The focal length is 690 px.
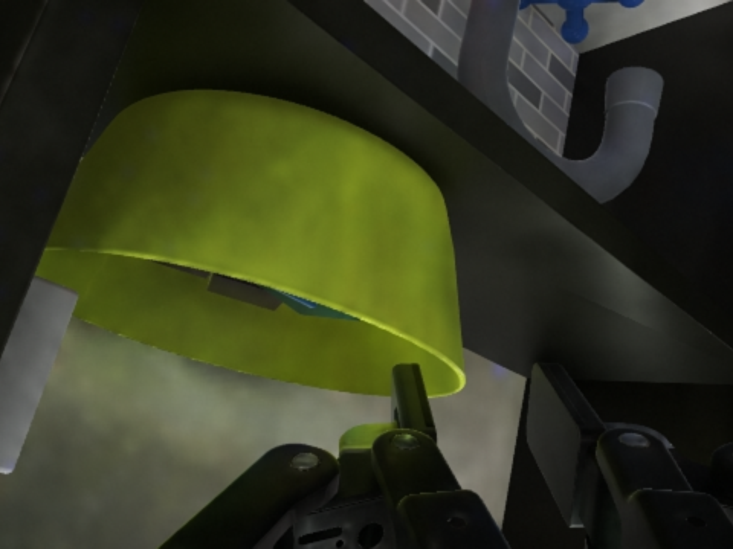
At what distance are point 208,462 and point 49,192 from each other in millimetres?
168

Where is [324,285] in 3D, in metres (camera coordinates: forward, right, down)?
(0.132, -0.008, 0.002)

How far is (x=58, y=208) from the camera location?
0.303 feet

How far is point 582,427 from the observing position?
0.446ft

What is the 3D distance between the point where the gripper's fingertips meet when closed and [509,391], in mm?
196

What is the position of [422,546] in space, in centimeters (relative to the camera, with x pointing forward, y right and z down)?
(9.1, 0.7, 3.6)

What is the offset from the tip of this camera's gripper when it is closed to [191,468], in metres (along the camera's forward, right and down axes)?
(0.064, -0.086, 0.037)

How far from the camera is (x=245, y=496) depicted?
108mm

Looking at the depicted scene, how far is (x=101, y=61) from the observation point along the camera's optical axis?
0.321 feet

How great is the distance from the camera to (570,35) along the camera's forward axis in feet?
1.099

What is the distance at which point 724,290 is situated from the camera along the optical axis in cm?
31.4

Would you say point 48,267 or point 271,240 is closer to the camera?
point 271,240

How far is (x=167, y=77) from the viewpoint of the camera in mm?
159

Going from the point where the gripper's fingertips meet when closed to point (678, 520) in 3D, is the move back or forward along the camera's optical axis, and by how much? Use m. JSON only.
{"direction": "back", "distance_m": 0.075}

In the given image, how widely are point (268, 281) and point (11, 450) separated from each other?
5.0 centimetres

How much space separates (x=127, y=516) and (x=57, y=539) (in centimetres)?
2.2

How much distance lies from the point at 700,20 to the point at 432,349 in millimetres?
326

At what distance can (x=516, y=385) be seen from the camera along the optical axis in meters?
0.365

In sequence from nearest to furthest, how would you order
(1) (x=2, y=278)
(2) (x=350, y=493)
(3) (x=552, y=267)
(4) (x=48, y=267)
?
(1) (x=2, y=278) < (2) (x=350, y=493) < (4) (x=48, y=267) < (3) (x=552, y=267)

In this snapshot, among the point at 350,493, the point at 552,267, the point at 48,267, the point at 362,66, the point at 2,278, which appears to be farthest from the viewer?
the point at 552,267

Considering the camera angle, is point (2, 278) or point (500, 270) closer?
point (2, 278)

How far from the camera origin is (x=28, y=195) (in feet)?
0.295

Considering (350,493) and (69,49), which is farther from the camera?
(350,493)

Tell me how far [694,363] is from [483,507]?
0.214m

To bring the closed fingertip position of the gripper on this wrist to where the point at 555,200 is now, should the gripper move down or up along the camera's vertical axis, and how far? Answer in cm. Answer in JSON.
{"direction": "up", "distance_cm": 5.0}

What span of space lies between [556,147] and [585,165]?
0.488 ft

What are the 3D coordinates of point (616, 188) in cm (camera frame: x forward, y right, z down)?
(27.3, 9.8, -3.4)
